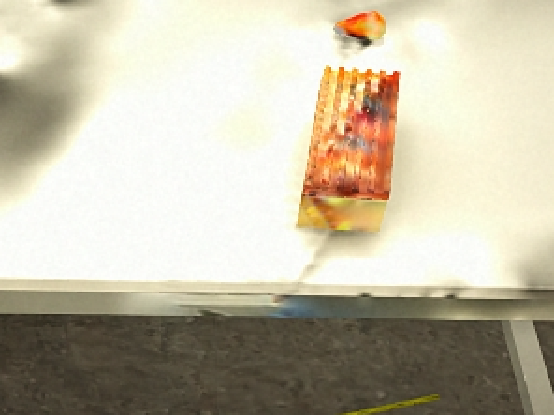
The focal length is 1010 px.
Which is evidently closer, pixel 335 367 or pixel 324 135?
pixel 324 135

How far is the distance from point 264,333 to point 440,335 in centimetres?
36.5

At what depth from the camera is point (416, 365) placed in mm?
2048

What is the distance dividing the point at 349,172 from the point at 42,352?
101.1 centimetres

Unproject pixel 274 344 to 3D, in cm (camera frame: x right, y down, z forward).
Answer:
(-0.6, 27.7, 204.6)

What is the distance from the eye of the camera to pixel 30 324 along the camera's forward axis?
79.45 inches

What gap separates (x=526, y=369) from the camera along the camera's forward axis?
181.7cm

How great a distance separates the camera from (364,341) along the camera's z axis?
207.5 cm

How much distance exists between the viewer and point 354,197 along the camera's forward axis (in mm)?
1176

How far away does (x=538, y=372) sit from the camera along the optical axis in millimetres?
1814

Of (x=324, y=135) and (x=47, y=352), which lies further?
(x=47, y=352)

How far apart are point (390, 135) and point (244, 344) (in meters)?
0.907

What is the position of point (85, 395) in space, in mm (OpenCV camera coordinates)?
(-364, 357, 1923)

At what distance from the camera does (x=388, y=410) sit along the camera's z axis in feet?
6.465

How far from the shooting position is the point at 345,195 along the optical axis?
1.173 meters

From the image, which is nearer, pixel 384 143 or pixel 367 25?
pixel 384 143

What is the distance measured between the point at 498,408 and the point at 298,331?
0.420 metres

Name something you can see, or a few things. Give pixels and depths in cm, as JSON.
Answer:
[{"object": "red-orange ridged block", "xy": [360, 109], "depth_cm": 126.6}, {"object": "small orange wedge", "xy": [375, 25], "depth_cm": 145.2}]
